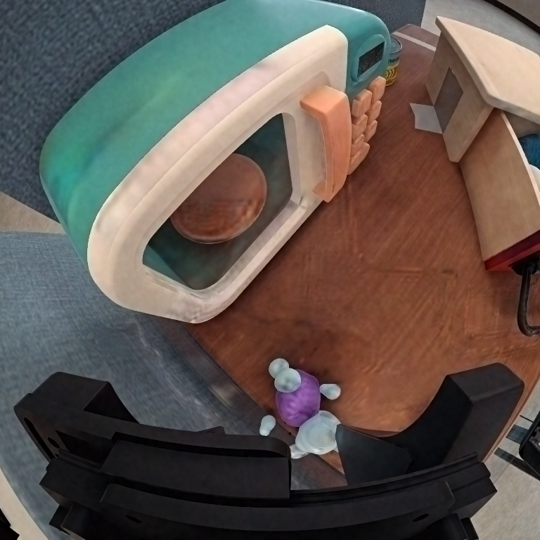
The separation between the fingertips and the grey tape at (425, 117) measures 12.8 inches.
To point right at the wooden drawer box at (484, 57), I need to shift 7.2 inches to the right and 10.9 inches up.
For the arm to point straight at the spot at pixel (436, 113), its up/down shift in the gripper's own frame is 9.4 inches up.
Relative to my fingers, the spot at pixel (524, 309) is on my right.
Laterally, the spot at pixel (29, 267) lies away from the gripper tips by 10.9 inches to the left.
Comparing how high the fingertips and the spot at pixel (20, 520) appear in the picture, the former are higher.
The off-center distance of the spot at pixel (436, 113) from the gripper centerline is 7.1 inches to the right.
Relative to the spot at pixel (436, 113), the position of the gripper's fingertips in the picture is lower.
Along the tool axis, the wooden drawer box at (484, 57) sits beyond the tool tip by 2.8 inches.
